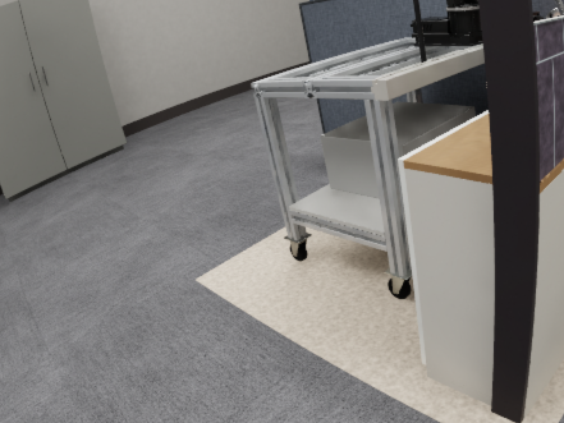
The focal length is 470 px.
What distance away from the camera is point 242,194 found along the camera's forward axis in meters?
1.978

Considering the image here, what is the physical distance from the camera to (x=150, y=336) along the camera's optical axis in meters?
1.203

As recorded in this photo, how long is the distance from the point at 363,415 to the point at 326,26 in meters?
1.571

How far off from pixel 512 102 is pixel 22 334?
1.515m

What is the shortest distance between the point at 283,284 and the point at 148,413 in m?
0.514

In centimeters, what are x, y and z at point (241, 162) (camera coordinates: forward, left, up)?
(239.6, 21.0, 24.6)

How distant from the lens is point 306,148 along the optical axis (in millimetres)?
2362

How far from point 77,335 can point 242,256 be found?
57.2cm

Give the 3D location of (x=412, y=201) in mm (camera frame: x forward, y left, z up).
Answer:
(690, -195, 16)

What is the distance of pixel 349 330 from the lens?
1041 mm

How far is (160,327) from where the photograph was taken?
1231 mm

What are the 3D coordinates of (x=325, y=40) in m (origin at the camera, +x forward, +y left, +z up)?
(1.912, -0.169, 0.728)

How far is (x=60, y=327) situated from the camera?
1346 mm

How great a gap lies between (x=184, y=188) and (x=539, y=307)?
186.2 cm

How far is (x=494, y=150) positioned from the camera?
52.6 centimetres

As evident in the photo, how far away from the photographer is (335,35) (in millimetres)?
1854

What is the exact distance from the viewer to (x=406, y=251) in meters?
1.034
